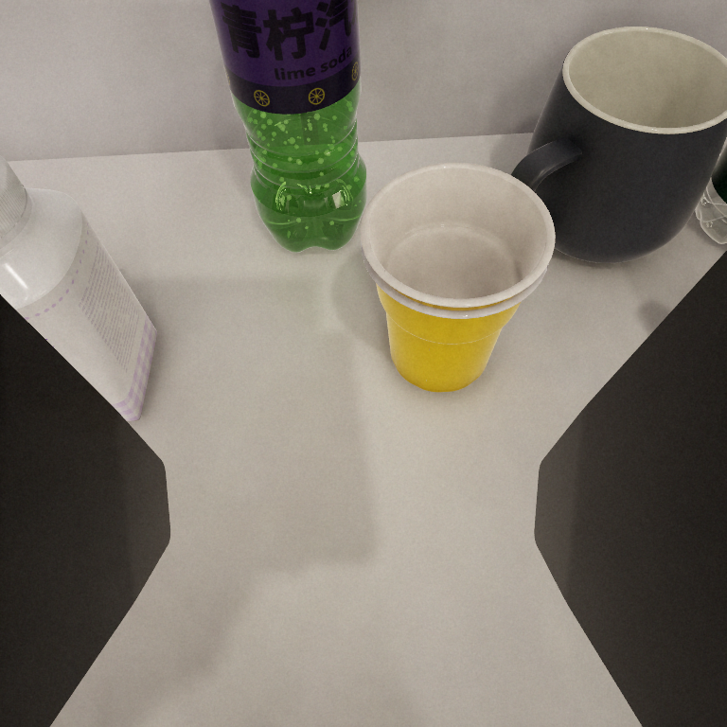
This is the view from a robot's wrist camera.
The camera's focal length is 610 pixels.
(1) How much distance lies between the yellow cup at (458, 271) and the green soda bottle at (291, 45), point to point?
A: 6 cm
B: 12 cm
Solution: B
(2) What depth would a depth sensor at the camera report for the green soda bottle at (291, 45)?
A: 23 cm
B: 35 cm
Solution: A
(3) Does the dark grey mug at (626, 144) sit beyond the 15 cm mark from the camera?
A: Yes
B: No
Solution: A
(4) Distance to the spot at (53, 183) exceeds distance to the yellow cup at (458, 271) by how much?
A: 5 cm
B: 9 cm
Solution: B
